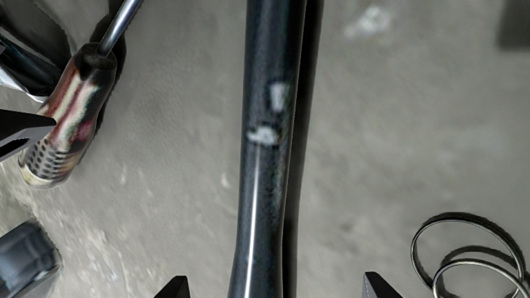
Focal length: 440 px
Operator: If I wanted my jaws lined up with the spot at pixel [524, 166], how far would I slide sideways? Measure in centimetres. Digits only. Positive means right.
Robot: 8.0
Operator: I need the approach-axis distance from the fingertips to the long black tube. Measure in centimetres. Digits only.
Robot: 7.2
Operator: How far ahead, along the approach direction, is the thin metal ring near [445, 218] from the gripper fingers? Measure in centimetres. Digits only.
Robot: 5.1
Operator: How deep is the spot at pixel [524, 166] relative to the fingertips, in the gripper's pointing direction? Measure in centimetres. Digits only.
Robot: 4.2
Operator: Along the tool's pointing axis, how far past the tip is the spot at pixel [479, 107]? Measure in centimetres. Digits only.
Robot: 5.3
Operator: The screwdriver: left or right of the hand?
Robot: left
Operator: Please report the left/right offset of the spot at pixel [479, 107] from the gripper. Measure in centimetres. Digits only. Positive means right.
Robot: 6.6
